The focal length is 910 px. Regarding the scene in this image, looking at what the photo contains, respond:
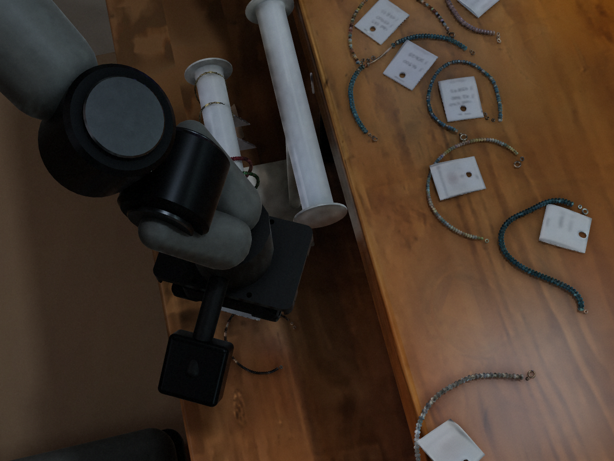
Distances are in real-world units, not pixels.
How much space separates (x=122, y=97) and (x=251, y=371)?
16.53 inches

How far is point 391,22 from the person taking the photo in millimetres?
763

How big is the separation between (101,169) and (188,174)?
0.210ft

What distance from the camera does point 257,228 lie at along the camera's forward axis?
0.604 metres

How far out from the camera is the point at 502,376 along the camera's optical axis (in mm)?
646

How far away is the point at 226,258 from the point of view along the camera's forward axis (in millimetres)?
576

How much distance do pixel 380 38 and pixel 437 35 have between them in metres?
0.047

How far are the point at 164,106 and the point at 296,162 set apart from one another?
22.6cm

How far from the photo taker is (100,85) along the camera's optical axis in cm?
48.4

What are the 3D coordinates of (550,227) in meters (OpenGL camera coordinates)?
(0.184, 0.002, -0.689)

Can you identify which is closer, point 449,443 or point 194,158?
point 194,158

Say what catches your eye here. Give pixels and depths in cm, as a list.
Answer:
- teal bead bracelet (515, 262): 67.8 cm

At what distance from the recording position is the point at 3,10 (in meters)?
0.470

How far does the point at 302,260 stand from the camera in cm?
64.3

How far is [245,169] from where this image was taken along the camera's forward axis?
3.068 ft

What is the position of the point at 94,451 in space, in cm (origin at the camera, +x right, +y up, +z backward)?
(-34.0, -35.4, -145.7)

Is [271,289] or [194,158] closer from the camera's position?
[194,158]

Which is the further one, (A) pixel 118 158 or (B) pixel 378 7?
(B) pixel 378 7
